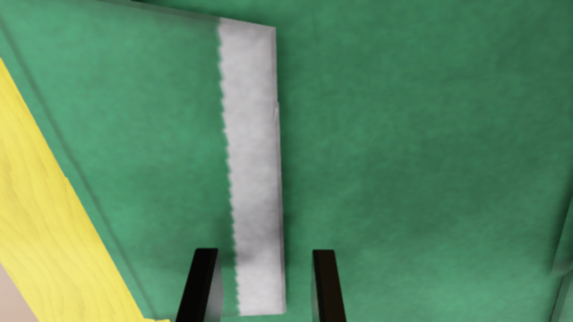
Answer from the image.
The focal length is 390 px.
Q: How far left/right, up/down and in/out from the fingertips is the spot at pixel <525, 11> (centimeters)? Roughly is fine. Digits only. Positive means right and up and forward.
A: +7, +8, +1
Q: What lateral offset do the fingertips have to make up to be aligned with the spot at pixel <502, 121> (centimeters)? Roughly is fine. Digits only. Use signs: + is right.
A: +7
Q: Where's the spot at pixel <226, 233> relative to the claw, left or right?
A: left
